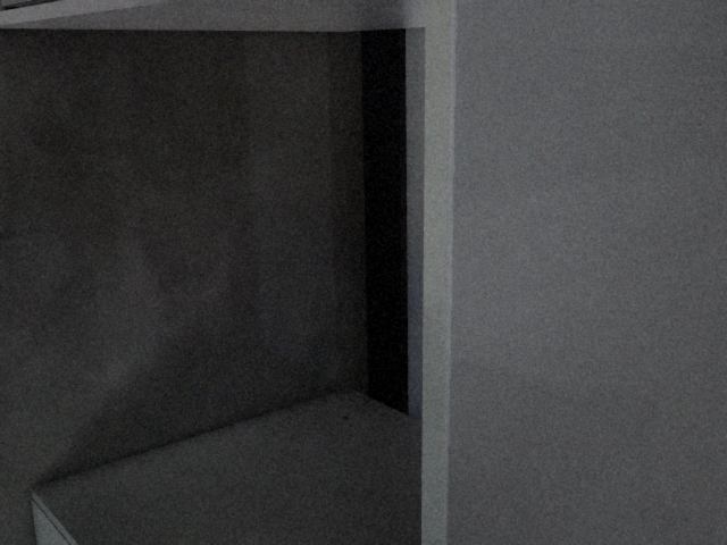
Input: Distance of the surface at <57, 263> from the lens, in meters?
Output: Roughly 0.927 m
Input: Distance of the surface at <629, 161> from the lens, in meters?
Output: Roughly 0.312 m
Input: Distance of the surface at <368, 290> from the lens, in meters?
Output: Roughly 1.213 m
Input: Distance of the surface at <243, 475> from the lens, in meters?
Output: Roughly 0.978 m
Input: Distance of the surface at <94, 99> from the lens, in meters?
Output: Roughly 0.918 m
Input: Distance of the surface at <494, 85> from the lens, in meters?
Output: Roughly 0.260 m
